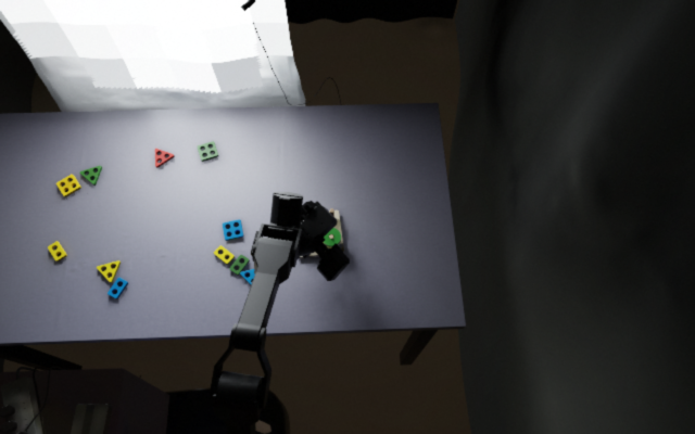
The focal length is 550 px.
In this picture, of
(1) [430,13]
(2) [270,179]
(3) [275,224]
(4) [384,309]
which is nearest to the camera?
(3) [275,224]

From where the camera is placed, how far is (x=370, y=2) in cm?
246.2

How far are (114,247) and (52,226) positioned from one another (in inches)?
6.48

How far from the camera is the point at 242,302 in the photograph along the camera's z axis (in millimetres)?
1246

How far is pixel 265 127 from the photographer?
4.693ft

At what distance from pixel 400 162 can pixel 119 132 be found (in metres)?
0.721

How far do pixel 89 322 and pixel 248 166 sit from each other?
0.509 meters

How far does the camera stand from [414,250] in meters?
1.301

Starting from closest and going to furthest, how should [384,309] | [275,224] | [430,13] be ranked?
1. [275,224]
2. [384,309]
3. [430,13]

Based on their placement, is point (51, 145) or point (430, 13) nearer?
point (51, 145)

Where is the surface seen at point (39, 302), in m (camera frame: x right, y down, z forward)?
(-0.691, 0.191, 1.240)

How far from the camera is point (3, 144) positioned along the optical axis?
1.400m

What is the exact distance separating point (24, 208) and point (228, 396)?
0.840 m

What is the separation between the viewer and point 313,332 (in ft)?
4.017

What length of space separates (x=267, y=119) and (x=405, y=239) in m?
0.479

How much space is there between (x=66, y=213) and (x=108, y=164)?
0.505ft

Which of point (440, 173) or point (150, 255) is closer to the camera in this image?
point (150, 255)

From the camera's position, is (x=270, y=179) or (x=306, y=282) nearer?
(x=306, y=282)

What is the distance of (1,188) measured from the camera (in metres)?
1.352

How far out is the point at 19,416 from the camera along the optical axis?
123.7 centimetres

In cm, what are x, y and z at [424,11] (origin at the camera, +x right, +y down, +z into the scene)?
(34.9, -93.8, 251.9)

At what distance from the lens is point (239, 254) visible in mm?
1291

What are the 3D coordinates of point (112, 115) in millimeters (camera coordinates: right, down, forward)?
(-612, -264, 1439)
